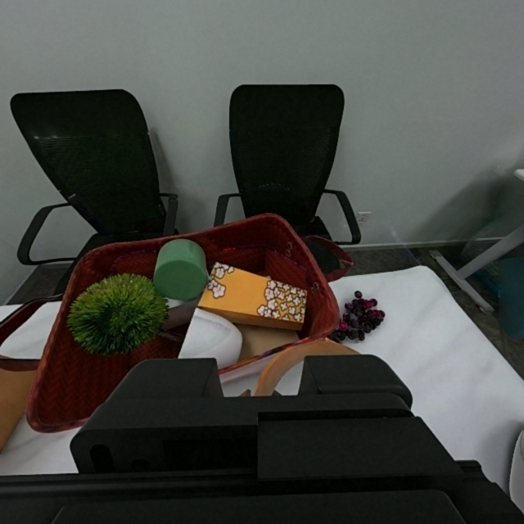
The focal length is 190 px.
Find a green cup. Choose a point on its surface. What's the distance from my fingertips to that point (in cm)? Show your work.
Where the fingertips would meet: pixel (259, 394), depth ≈ 13.8 cm
Green cup: pixel (182, 273), depth ≈ 29.4 cm
Forward = object depth - fingertip depth = 29.4 - 13.8 = 15.6 cm
Right of the fingertips ≈ -12.0 cm
Down from the fingertips ≈ -7.9 cm
Total distance = √(forward² + right² + down²) = √(15.6² + (-12.0)² + (-7.9)²) = 21.2 cm
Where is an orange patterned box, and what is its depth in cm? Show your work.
Position in the image: (221, 293)
Opposite edges: (205, 286), (303, 317)
Size in pixels = √((303 - 205)² + (317 - 286)²) = 103 px
Actual size ≈ 16.6 cm
Distance from the camera = focal length × actual size / size in pixels = 190 × 16.6 / 103 = 30.6 cm
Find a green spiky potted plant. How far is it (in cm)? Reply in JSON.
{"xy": [101, 310], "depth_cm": 24.7}
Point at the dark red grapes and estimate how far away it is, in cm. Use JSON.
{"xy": [377, 317], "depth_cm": 39.3}
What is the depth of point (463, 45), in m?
0.674
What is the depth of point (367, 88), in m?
0.745
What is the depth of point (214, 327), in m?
0.274
